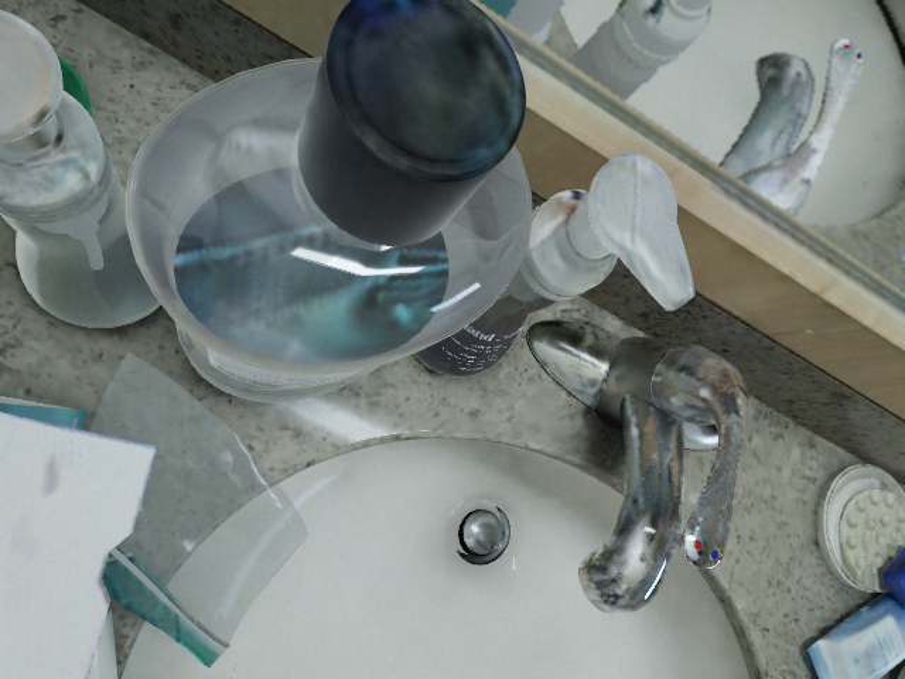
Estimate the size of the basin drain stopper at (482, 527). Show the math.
Physical size: about 3.6 cm
Edges: (482, 509), (482, 554)
Size in the image = 554 - 509 = 45 px
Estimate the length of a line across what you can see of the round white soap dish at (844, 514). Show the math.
Physical size: about 9.0 cm
Edges: (860, 463), (860, 589)
Size in the image = 589 - 463 = 126 px
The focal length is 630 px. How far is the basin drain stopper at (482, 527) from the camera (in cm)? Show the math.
Depth = focal length * physical size / size in the image = 630 * 3.6 / 45 = 50.4 cm
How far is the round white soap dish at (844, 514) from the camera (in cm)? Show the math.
Depth = focal length * physical size / size in the image = 630 * 9.0 / 126 = 45.0 cm
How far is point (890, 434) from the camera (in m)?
0.431
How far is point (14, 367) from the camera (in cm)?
31.9
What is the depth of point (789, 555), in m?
0.457
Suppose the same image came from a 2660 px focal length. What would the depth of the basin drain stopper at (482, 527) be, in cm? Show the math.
Depth = focal length * physical size / size in the image = 2660 * 3.6 / 45 = 212.8 cm
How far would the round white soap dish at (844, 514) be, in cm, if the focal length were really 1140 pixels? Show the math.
Depth = focal length * physical size / size in the image = 1140 * 9.0 / 126 = 81.4 cm
